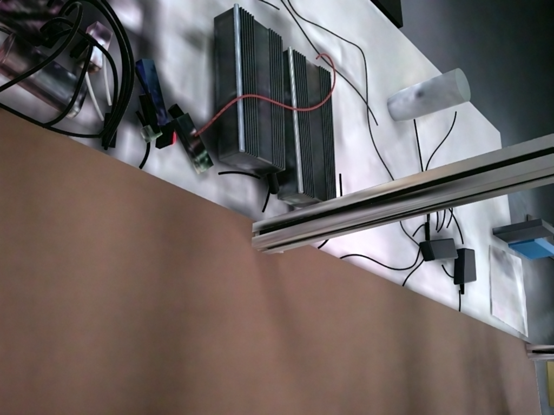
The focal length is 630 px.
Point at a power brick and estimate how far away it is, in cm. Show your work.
Position in the image: (446, 246)
Opposite edges: (437, 239), (439, 260)
Span in the image = √((439 − 437)² + (260 − 239)²) = 21 px
True span ≈ 4.9 cm
Depth = focal length × true span / span in the image = 630 × 4.9 / 21 = 147.0 cm
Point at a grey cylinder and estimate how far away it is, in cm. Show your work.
Position in the image: (400, 110)
Opposite edges: (387, 109), (468, 83)
Span in the image = √((468 − 387)² + (109 − 83)²) = 85 px
True span ≈ 18.2 cm
Depth = focal length × true span / span in the image = 630 × 18.2 / 85 = 134.9 cm
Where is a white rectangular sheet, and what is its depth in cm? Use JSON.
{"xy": [507, 275], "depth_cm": 176.6}
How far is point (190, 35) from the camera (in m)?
0.957
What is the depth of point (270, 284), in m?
0.960
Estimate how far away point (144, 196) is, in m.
0.803
